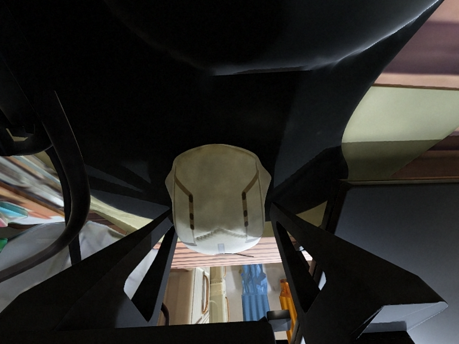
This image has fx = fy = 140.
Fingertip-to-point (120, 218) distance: 10 cm.
